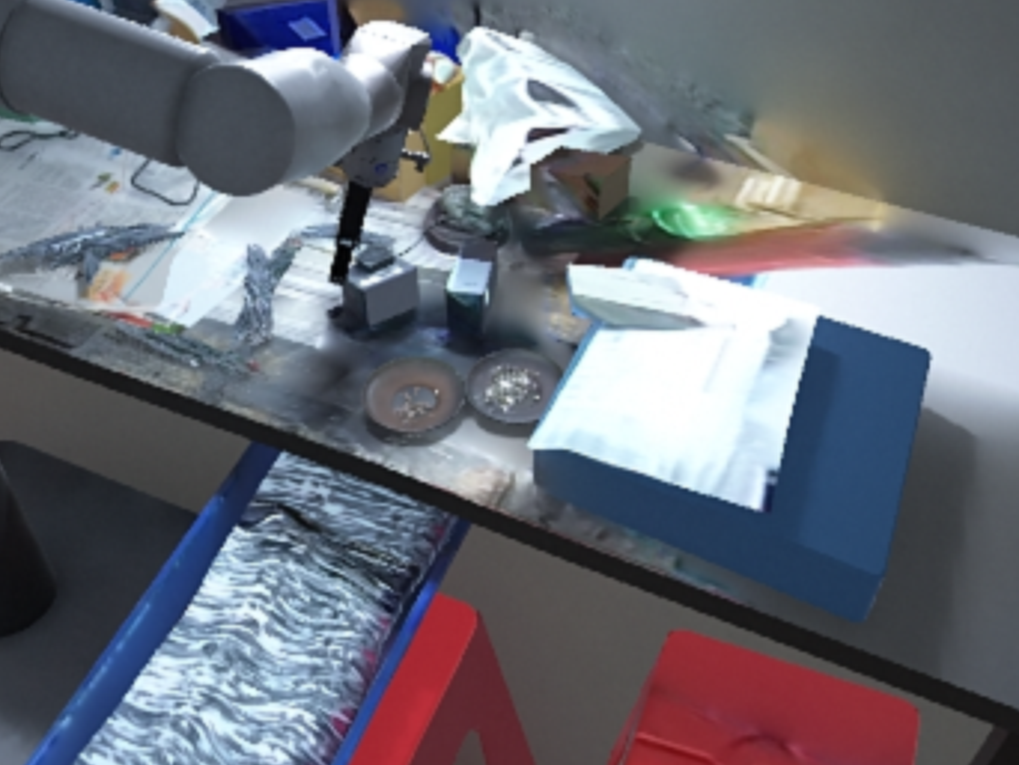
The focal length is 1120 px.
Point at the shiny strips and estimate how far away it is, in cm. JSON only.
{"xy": [245, 578], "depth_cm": 125.2}
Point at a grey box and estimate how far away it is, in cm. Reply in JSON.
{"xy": [376, 281], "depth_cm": 133.8}
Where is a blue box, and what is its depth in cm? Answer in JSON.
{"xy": [761, 477], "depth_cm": 105.5}
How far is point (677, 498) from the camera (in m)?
1.086
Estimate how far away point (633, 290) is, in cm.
123.7
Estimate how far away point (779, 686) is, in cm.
121.1
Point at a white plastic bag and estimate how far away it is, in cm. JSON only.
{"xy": [496, 117], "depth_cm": 148.2}
